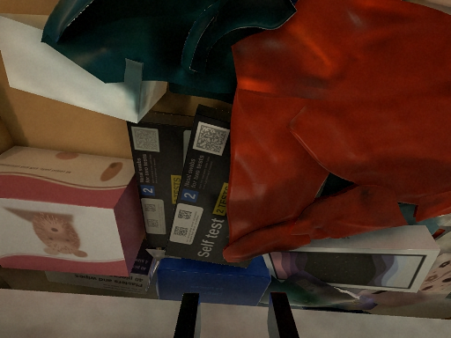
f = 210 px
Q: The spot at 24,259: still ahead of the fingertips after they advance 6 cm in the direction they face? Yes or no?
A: yes
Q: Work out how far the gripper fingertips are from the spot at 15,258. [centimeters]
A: Something like 25.6 cm.
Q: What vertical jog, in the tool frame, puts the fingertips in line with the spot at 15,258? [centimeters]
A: The TCP, moving up or down in the gripper's frame to center on the spot at 15,258, needs to go 6.7 cm down.
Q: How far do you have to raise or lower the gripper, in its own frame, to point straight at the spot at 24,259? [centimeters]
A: In the gripper frame, the vertical correction needed to align with the spot at 24,259 is 6.9 cm down.
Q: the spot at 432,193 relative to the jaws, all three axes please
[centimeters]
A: The move is 18.6 cm right, 0.9 cm up and 10.3 cm forward.
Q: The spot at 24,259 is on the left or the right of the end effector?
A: It's left for the spot at 24,259.
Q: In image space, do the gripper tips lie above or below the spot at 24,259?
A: The gripper tips appear below the spot at 24,259 in the frame.
